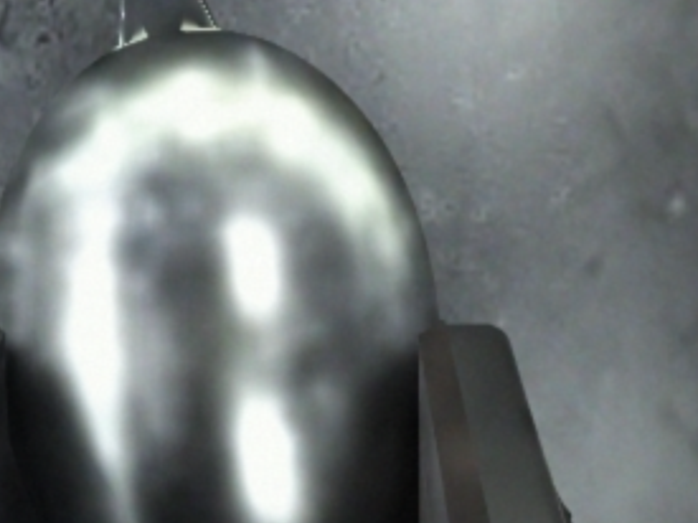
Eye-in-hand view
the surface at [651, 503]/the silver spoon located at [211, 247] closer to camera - the silver spoon located at [211, 247]
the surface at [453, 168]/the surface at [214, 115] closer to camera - the surface at [214, 115]
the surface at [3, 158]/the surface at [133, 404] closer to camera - the surface at [133, 404]
